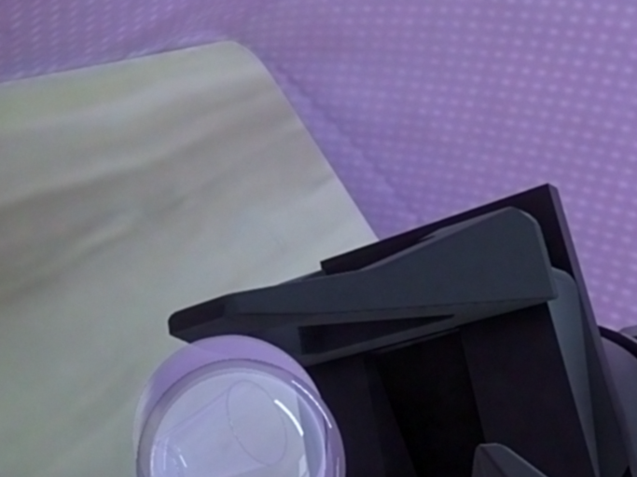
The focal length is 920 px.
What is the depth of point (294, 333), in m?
0.198
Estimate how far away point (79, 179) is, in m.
0.435
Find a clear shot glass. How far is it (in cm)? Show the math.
Position in the image: (211, 417)
Endpoints: (136, 468), (342, 443)
Size in pixels = √((342 - 136)² + (468 - 443)²) = 208 px
Actual size ≈ 2.3 cm
Distance from the camera = focal length × actual size / size in pixels = 920 × 2.3 / 208 = 10.2 cm
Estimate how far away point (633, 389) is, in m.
0.224
